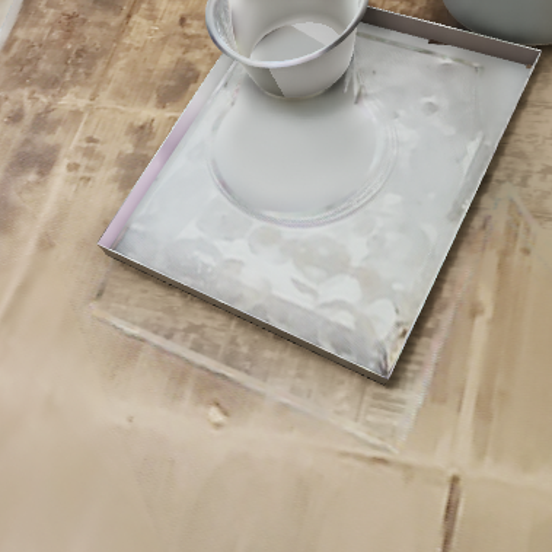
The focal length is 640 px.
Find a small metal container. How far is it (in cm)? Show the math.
Position in the image: (325, 67)
Edges: (218, 48), (353, 48)
Apparent size = 353 - 218 = 135 px
Real size: about 12.8 cm
Distance from the camera = focal length * real size / apparent size = 640 * 12.8 / 135 = 60.7 cm
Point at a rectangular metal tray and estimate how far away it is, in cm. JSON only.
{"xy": [227, 192], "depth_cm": 59.3}
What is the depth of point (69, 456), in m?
0.529
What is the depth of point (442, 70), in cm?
61.5
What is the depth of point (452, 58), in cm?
61.9
